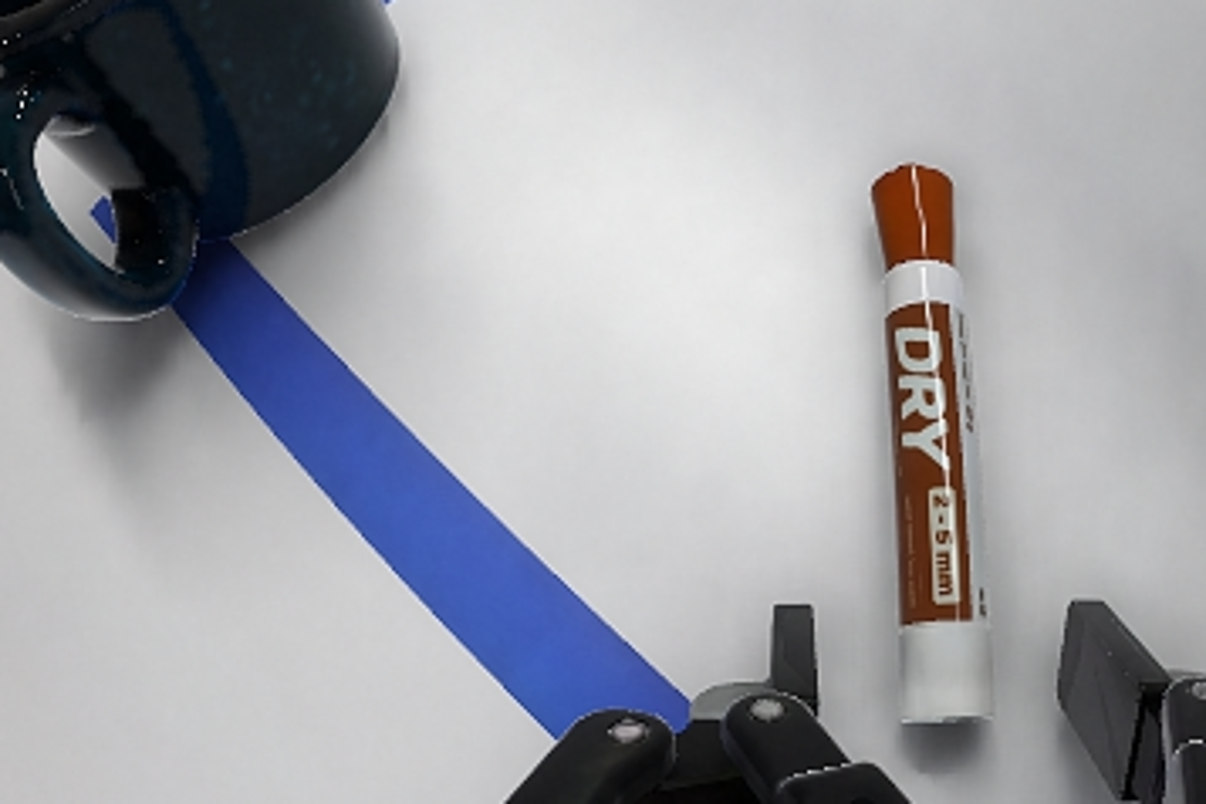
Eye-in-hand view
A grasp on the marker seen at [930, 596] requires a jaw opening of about 1.7 centimetres.
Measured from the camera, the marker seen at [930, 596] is 15.9 centimetres away.
